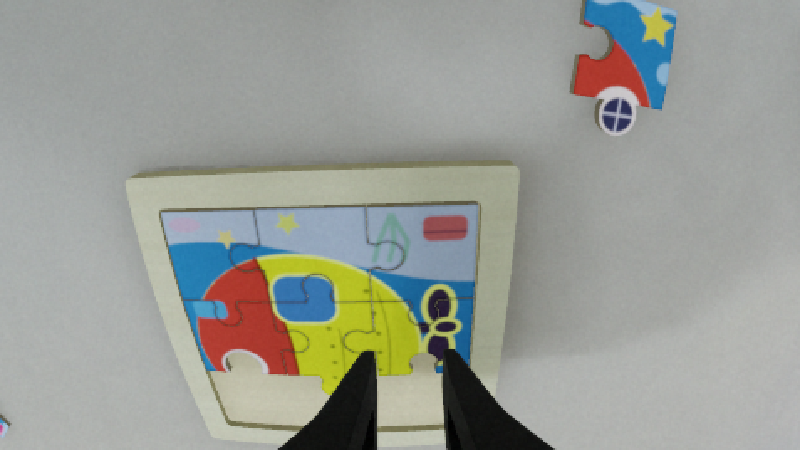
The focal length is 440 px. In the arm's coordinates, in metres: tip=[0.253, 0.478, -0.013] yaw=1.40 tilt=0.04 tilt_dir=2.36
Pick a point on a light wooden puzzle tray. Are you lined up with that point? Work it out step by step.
Light wooden puzzle tray: at (290, 408)
Spot straight below the gripper: (406, 326)
Offset right in the picture ≈ -0.042 m
Offset up in the picture ≈ -0.040 m
Picture right, in the arm's axes = (cos(yaw), sin(yaw)) = (cos(1.40), sin(1.40)) = (0.170, 0.985)
Picture up, in the arm's axes = (-sin(yaw), cos(yaw)) = (-0.985, 0.170)
Move = offset right · picture right + offset up · picture up = -0.042 · (0.170, 0.985) + (-0.040) · (-0.985, 0.170) = (0.032, -0.048) m
Goal = tip + move = (0.253, 0.478) + (0.032, -0.048) = (0.285, 0.430) m
Distance to move = √(0.032² + (-0.048)²) = 0.058 m
Lined up (within 0.02 m)? 0.058 ≥ 0.02, so no
